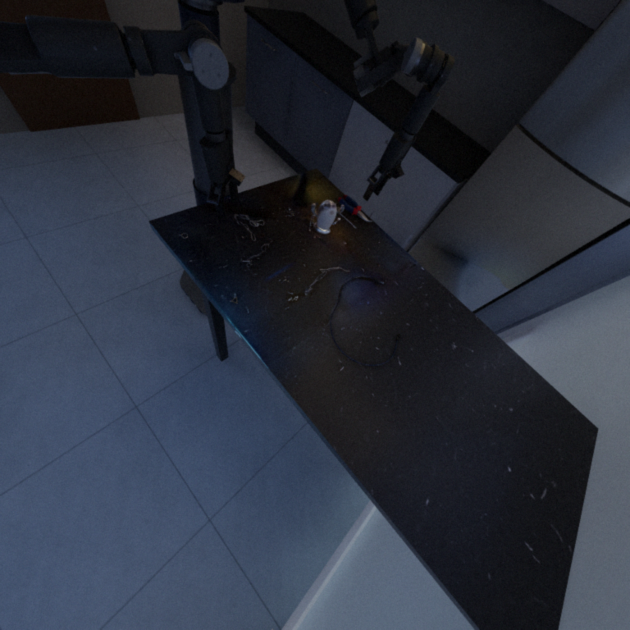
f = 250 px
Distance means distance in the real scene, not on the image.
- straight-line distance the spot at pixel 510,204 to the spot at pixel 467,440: 1277 mm
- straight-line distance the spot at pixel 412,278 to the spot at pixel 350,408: 514 mm
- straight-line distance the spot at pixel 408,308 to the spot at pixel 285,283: 400 mm
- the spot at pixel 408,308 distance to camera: 803 mm
